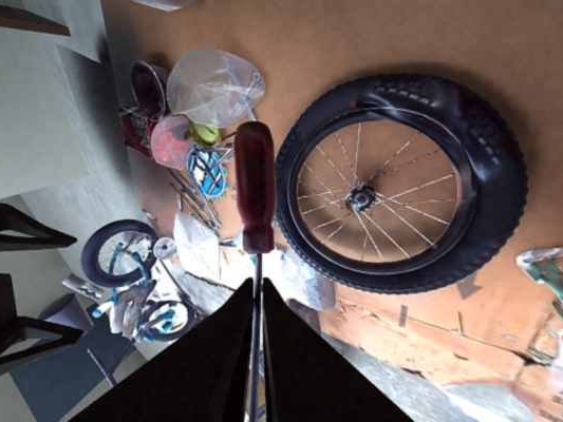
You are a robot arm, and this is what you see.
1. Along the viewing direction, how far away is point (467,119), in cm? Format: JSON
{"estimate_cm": 31.2}
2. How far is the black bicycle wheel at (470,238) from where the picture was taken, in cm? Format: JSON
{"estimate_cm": 35.5}
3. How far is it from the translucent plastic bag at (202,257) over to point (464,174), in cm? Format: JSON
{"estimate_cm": 88.9}
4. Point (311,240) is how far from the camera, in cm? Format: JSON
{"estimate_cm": 51.4}
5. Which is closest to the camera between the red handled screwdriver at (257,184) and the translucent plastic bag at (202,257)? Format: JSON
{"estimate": "red handled screwdriver"}
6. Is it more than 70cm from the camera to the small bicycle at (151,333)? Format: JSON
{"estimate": true}
